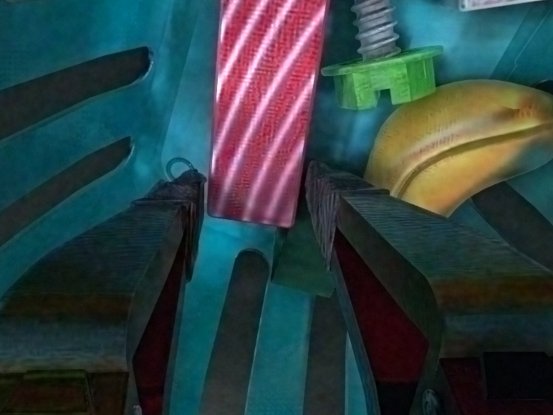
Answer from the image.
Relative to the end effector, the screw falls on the right.
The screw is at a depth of 14 cm.
